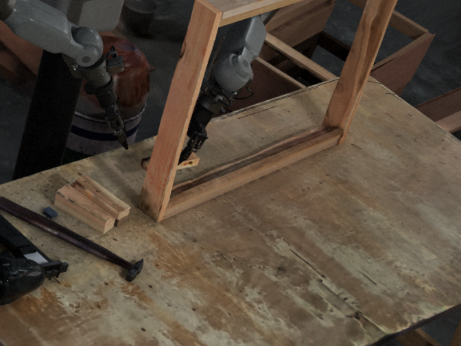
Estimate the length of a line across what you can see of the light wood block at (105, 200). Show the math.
True size: about 16.2 cm
Opposite edges: (77, 179), (126, 215)
Size in pixels = sqrt((126 - 77)^2 + (215 - 179)^2) = 61 px
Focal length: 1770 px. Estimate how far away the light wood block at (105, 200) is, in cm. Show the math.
Distance = focal length * true size / size in pixels = 1770 * 16.2 / 61 = 470.1 cm
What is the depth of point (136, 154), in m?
4.81
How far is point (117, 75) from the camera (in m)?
5.44
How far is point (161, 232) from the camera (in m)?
4.54
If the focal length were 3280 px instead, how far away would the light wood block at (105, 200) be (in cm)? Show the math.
Distance = focal length * true size / size in pixels = 3280 * 16.2 / 61 = 871.1 cm
